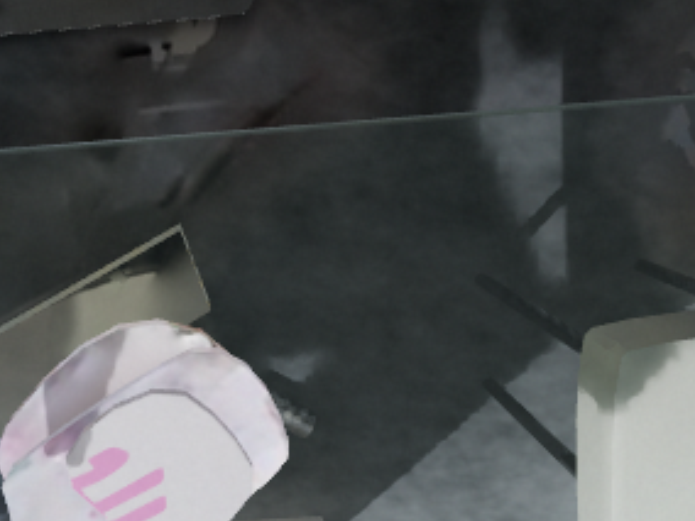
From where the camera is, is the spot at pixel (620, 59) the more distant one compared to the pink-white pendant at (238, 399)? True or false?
True
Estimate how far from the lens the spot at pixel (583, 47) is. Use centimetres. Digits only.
102.0
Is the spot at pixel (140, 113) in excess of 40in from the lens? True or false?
False
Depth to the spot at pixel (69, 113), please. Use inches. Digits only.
30.7
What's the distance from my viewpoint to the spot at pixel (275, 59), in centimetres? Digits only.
86.4
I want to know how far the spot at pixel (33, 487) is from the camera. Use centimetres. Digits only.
15.4
